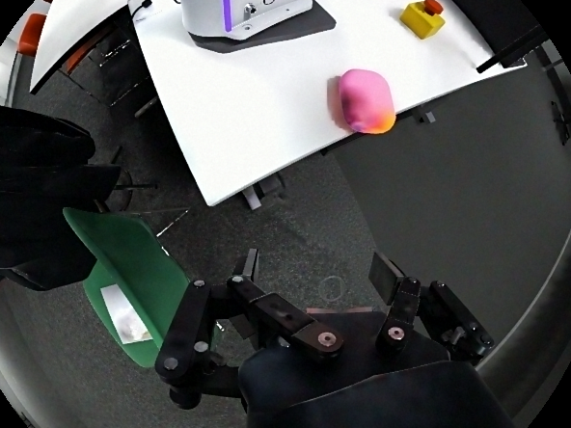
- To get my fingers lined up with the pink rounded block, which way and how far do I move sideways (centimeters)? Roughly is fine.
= right: 9
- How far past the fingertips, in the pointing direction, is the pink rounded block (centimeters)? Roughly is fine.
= 14
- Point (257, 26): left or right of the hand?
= left
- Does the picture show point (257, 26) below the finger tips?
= no
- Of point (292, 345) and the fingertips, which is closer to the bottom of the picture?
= point (292, 345)
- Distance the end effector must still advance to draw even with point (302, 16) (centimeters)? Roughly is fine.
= 21
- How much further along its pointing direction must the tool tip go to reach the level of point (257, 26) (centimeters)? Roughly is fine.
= 17
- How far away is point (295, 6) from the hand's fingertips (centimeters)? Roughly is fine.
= 39
